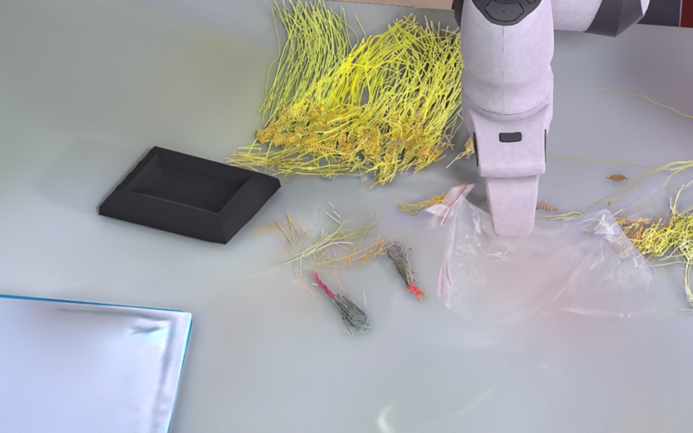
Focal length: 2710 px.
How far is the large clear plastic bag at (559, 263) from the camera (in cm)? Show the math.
Actual size ≈ 21.3 cm
Endpoints: (444, 248), (660, 277)
Size in pixels = √((660 - 444)² + (277 - 248)²) = 218 px
Distance = focal length · actual size / size in pixels = 2710 · 21.3 / 218 = 264.8 cm
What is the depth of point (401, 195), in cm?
273.8
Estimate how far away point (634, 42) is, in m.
2.861
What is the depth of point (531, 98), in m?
2.555
